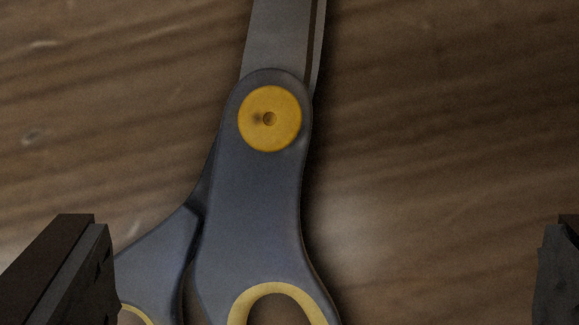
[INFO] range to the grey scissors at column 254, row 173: 17 cm.
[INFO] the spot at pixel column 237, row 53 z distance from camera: 18 cm.
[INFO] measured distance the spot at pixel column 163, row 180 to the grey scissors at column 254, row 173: 3 cm.
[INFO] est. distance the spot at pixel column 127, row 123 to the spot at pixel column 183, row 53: 2 cm.
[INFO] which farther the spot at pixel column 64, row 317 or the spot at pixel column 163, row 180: The spot at pixel column 163, row 180.
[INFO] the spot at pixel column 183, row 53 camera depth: 18 cm.
